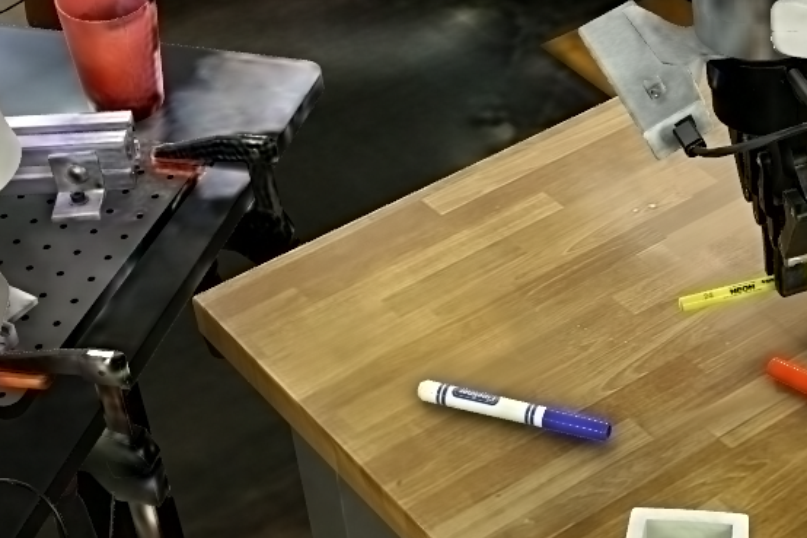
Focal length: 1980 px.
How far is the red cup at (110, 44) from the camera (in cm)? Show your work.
True span ≈ 7.0 cm
Edge pixels: (68, 48), (158, 40)
Span in the image = √((158 − 68)² + (48 − 40)²) = 90 px
Distance from the camera = focal length × true span ÷ span in the image = 1980 × 7.0 ÷ 90 = 154.0 cm
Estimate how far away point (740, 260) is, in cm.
146.0
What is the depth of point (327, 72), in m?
3.051
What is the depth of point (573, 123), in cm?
160.2
